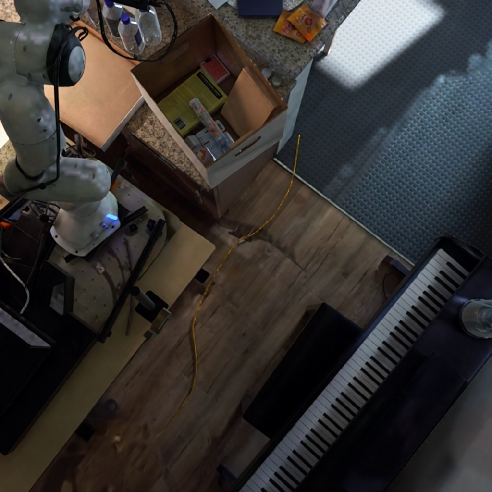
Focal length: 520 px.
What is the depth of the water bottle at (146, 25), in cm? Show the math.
Real size ≈ 6.7 cm
Edges: (138, 28), (158, 23)
Apparent size = √((158 - 138)² + (28 - 23)²) = 21 px
Distance from the camera = focal length × real size / apparent size = 520 × 6.7 / 21 = 165.9 cm
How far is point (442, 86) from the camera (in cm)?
274.2
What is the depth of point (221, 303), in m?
2.56
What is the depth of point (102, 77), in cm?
182.7
